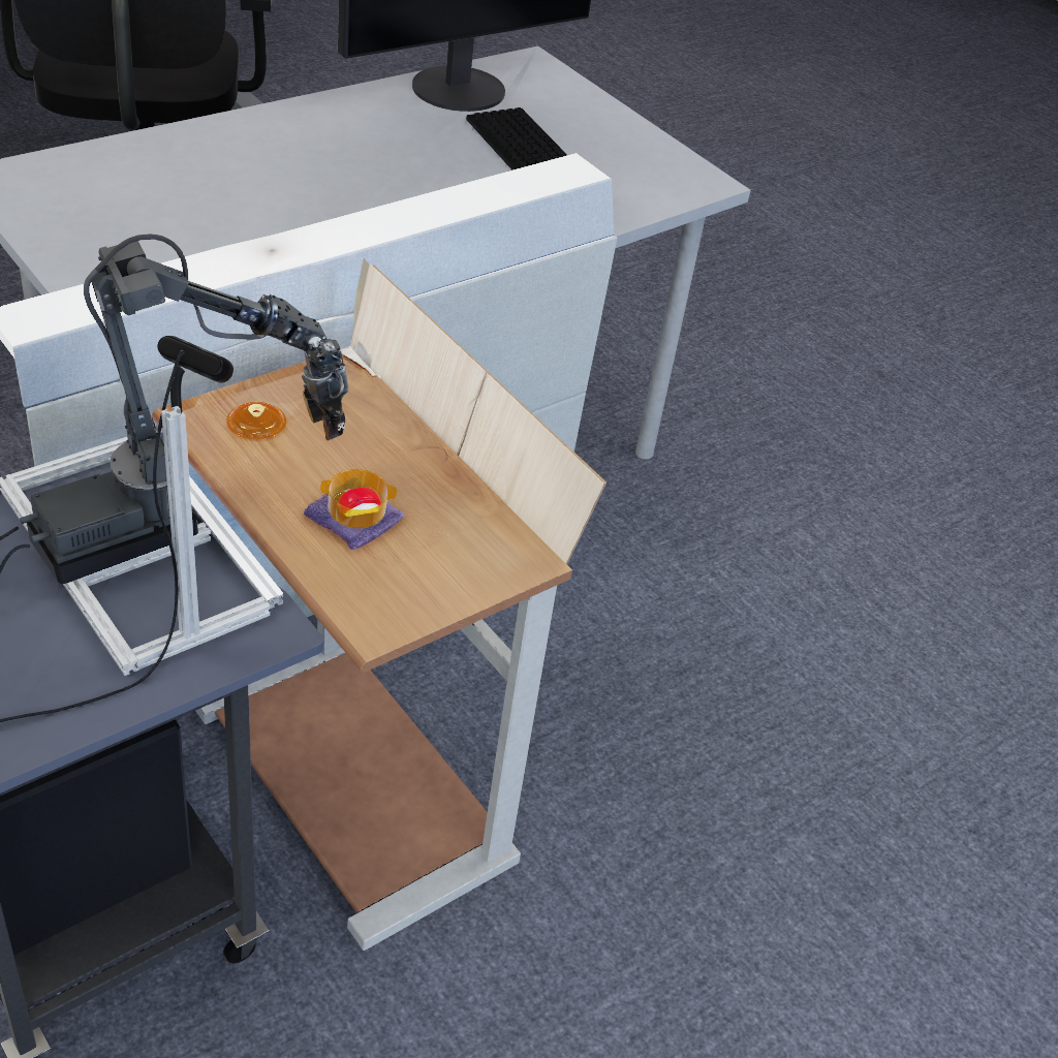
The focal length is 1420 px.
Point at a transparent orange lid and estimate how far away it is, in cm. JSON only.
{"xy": [260, 413], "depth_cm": 212.1}
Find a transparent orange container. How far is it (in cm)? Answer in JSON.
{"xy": [365, 480], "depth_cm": 201.5}
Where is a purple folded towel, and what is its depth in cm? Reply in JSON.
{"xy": [319, 508], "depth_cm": 199.2}
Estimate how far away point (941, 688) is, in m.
2.874
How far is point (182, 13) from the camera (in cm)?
317.7
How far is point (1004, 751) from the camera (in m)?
2.768
